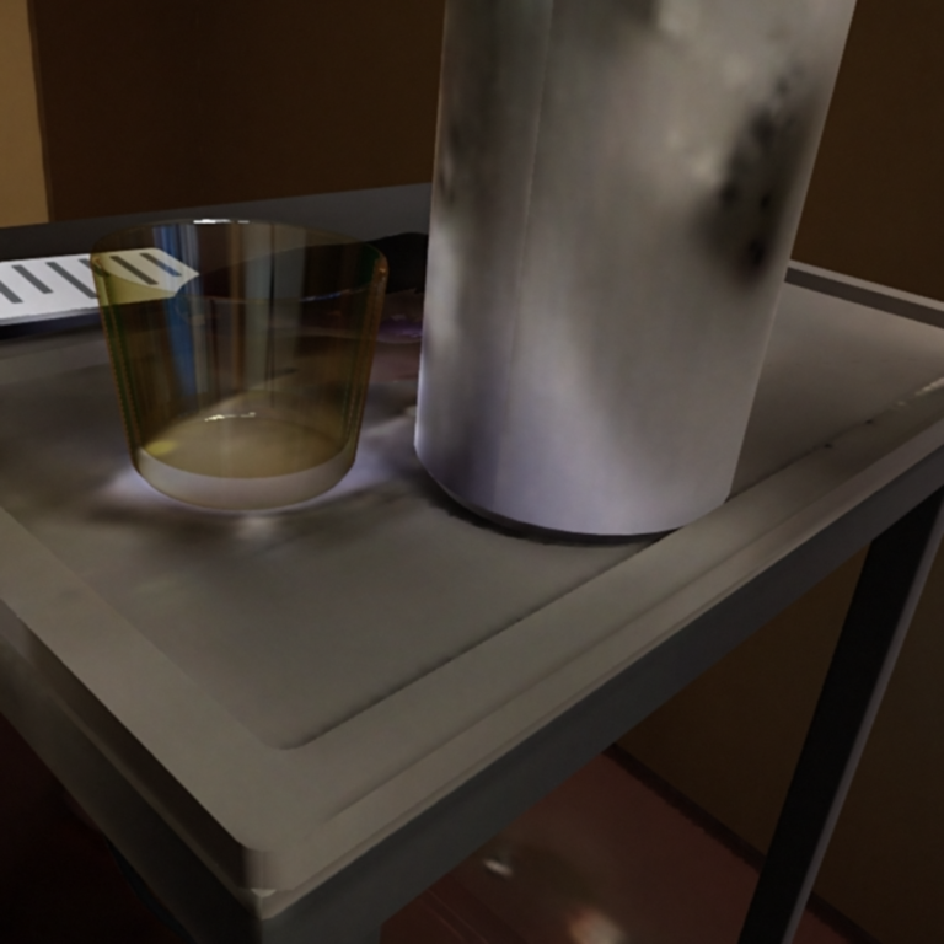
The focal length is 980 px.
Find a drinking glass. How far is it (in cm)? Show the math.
Location: (252, 353)
Endpoints: (110, 363), (372, 363)
Apparent size = 372 - 110 = 262 px
Real size ≈ 6.2 cm
Distance = focal length · real size / apparent size = 980 · 6.2 / 262 = 23.2 cm
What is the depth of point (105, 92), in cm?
150.2
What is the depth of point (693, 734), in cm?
92.2
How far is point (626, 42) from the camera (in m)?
0.189
